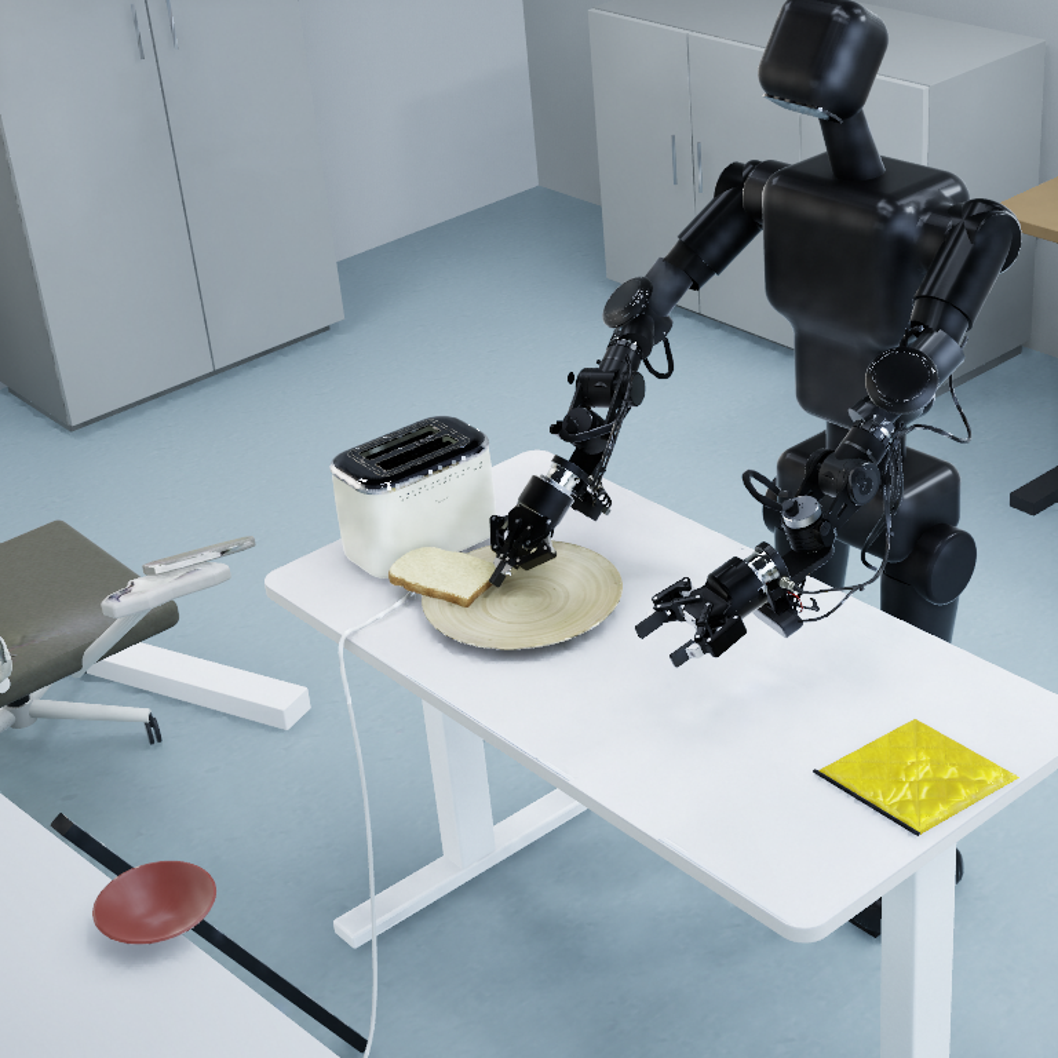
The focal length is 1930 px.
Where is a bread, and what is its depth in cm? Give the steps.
Position in the image: (473, 580)
Edge pixels: (397, 560), (489, 588)
Apparent size = √((489 − 397)² + (588 − 560)²) = 96 px
Real size ≈ 15.1 cm
Depth = focal length × real size ÷ apparent size = 1930 × 15.1 ÷ 96 = 303.6 cm
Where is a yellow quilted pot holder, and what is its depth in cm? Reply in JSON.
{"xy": [903, 790], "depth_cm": 244.7}
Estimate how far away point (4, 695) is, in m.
3.38
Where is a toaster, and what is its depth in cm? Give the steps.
Position in the image: (402, 504)
Edge pixels: (339, 523), (491, 466)
Apparent size = √((491 − 339)² + (523 − 466)²) = 162 px
Real size ≈ 25.5 cm
Depth = focal length × real size ÷ apparent size = 1930 × 25.5 ÷ 162 = 303.8 cm
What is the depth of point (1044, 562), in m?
4.25
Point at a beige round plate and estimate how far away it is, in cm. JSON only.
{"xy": [582, 598], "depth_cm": 289.7}
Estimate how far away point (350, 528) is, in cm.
300.9
